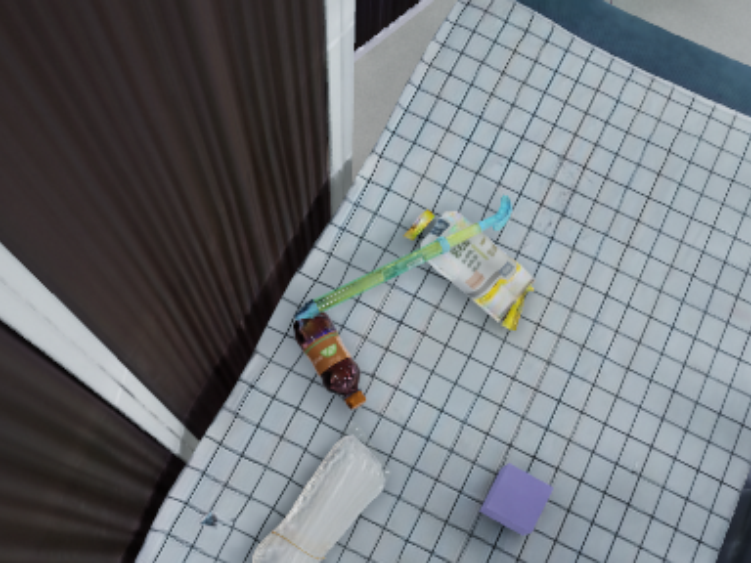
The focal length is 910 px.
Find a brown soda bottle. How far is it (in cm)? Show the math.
Position in the image: (335, 356)
Endpoints: (306, 318), (352, 394)
Size in pixels = sqrt((352 - 306)^2 + (394 - 318)^2) = 89 px
Actual size ≈ 12.6 cm
Depth = focal length * actual size / size in pixels = 910 * 12.6 / 89 = 128.8 cm
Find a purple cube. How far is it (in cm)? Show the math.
Position in the image: (513, 505)
Endpoints: (502, 524), (530, 475)
Size in pixels = sqrt((530 - 502)^2 + (524 - 475)^2) = 56 px
Actual size ≈ 7.7 cm
Depth = focal length * actual size / size in pixels = 910 * 7.7 / 56 = 125.1 cm
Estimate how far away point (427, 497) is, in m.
1.296
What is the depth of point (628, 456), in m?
1.334
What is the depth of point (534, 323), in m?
1.389
